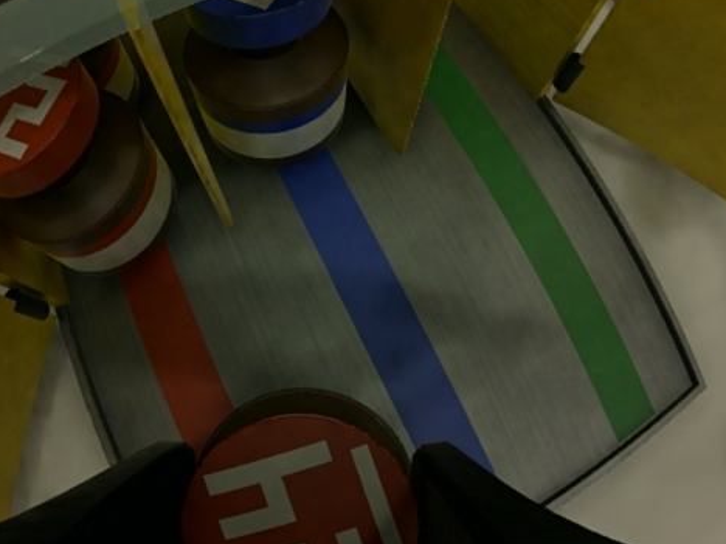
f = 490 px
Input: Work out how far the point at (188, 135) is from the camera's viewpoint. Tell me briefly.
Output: It's roughly 8.2 centimetres from the lens.
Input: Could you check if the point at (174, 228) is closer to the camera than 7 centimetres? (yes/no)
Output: No
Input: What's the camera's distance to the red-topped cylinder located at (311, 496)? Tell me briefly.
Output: About 6.1 centimetres from the camera.
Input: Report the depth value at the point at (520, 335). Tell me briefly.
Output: Roughly 13.0 centimetres from the viewpoint.
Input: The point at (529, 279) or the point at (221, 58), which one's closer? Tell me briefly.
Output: The point at (221, 58) is nearer.
